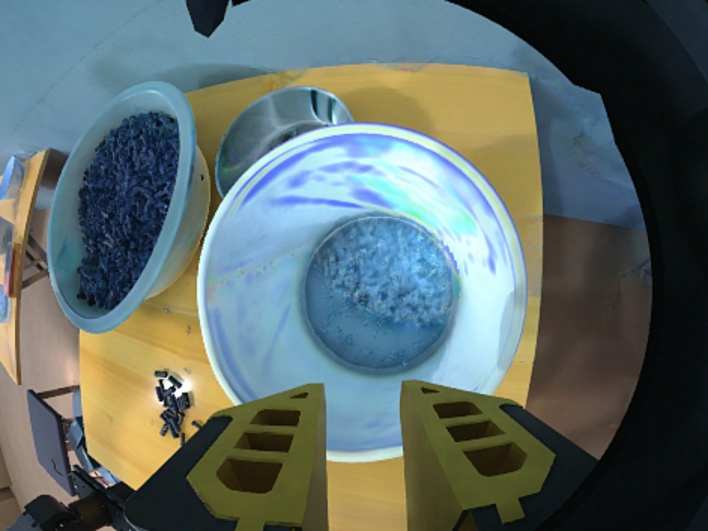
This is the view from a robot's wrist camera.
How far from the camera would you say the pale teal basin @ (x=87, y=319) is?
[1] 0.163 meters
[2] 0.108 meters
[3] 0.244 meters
3
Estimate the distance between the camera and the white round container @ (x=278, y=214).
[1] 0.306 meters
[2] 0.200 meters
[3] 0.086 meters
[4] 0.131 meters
2
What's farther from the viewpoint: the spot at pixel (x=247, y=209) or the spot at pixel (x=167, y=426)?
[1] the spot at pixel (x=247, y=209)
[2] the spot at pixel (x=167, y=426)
2
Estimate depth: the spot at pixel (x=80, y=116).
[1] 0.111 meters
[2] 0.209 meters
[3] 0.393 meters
3
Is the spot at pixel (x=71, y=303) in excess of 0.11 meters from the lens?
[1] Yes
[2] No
1
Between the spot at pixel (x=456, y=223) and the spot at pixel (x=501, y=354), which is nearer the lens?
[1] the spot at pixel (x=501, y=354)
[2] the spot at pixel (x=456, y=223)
1
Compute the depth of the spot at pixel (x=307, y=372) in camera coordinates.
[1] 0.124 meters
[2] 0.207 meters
2
